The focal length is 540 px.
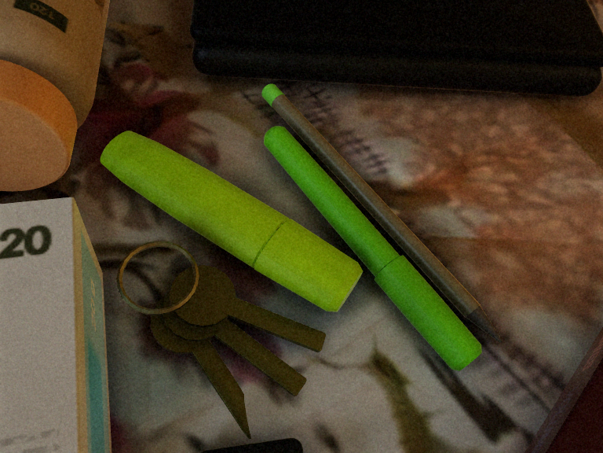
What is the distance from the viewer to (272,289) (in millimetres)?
194

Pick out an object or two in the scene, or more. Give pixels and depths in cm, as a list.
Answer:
- green pen (313, 180): 20.7 cm
- yellow highlighter (221, 199): 19.2 cm
- slim pen (373, 204): 21.1 cm
- key ring (192, 325): 17.7 cm

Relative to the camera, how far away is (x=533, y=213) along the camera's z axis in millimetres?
229

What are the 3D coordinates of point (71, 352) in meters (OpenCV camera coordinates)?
(-0.053, 0.029, 0.125)

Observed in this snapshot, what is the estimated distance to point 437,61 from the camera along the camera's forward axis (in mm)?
242

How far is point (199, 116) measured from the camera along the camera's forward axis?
233mm

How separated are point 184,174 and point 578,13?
0.665 ft

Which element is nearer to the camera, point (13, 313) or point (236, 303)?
point (13, 313)

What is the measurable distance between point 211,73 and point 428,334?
0.477 ft

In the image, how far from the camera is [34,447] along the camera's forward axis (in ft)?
0.38

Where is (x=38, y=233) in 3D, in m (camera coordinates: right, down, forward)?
(-0.068, 0.002, 0.139)

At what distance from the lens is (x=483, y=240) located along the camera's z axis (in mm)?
218

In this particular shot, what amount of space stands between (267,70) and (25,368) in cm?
16.2

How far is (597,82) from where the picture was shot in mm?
251

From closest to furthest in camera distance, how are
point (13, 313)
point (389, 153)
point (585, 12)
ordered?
point (13, 313), point (389, 153), point (585, 12)

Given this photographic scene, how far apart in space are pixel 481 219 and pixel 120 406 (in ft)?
0.50

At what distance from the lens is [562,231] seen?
227 millimetres

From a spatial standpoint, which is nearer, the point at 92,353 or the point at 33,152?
the point at 92,353
